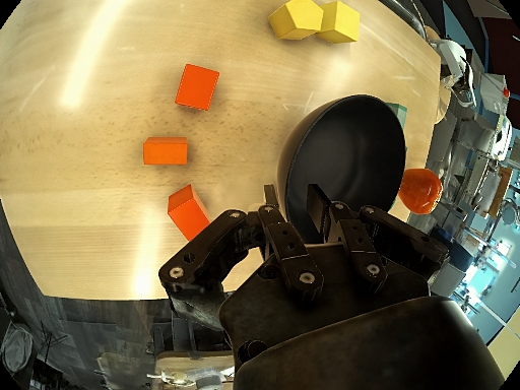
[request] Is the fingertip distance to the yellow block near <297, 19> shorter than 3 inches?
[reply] No
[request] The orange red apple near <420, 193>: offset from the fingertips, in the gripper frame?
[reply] Right by 9.2 inches; down by 1.5 inches; forward by 3.2 inches
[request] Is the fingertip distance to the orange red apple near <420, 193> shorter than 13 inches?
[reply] Yes
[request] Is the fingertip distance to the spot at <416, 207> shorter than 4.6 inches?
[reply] No
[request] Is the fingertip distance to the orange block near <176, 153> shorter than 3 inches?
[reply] No
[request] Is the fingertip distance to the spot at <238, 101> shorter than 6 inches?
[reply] Yes
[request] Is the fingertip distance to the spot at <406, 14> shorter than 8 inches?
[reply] No
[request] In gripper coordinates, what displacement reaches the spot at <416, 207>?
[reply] Right by 9.2 inches; down by 2.5 inches; forward by 3.2 inches
